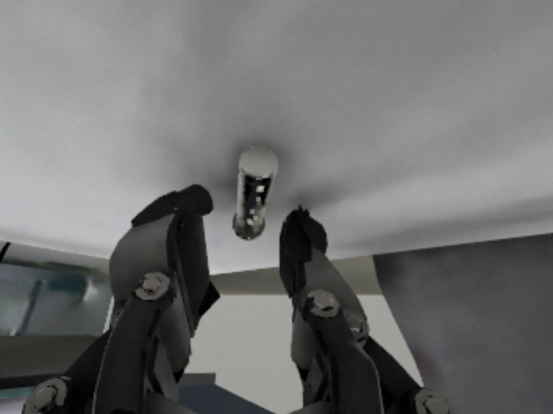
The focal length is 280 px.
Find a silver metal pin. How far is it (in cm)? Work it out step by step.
Location: (250, 183)
Endpoints: (237, 191), (270, 195)
Size in the image = sqrt((270 - 237)^2 + (195 - 191)^2) = 33 px
Physical size: about 1.1 cm
Depth = focal length * physical size / size in the image = 280 * 1.1 / 33 = 9.3 cm
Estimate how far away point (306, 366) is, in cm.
9.2
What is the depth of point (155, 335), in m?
0.07
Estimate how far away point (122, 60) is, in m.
0.06
